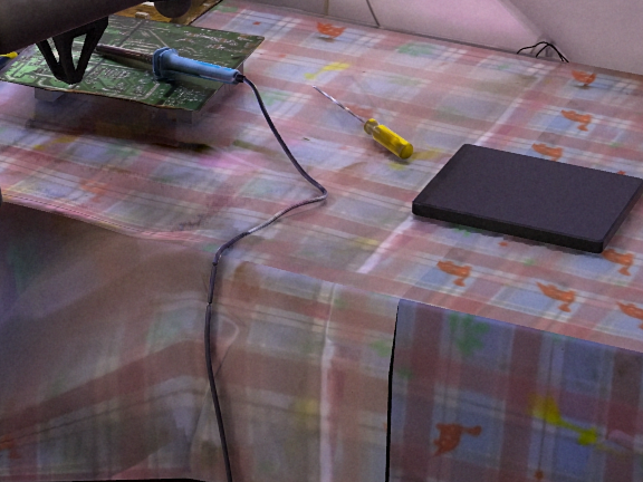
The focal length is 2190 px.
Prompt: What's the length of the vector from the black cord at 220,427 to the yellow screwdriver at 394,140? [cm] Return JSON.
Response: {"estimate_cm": 41}

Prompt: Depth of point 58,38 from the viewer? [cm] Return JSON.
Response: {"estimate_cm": 234}

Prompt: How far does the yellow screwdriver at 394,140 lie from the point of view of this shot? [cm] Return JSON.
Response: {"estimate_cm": 243}

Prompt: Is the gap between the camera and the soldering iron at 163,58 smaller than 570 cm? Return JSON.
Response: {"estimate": true}

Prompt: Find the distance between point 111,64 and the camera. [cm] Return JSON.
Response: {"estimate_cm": 254}

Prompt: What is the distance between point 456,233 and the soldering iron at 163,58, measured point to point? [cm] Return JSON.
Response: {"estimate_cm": 43}

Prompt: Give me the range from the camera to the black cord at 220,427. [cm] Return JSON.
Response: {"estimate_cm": 223}

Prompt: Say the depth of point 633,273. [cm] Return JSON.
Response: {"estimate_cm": 221}

